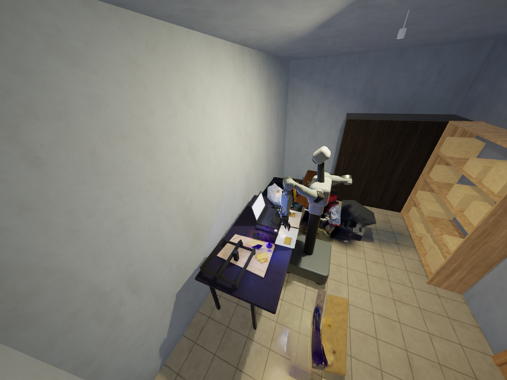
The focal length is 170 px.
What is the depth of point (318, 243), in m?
2.466
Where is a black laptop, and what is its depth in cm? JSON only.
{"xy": [270, 215], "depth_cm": 219.1}
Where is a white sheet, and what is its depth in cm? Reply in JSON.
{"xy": [292, 235], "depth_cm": 194.2}
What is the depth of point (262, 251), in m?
1.762
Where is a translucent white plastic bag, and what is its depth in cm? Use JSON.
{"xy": [275, 199], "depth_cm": 243.7}
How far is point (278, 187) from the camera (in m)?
2.645
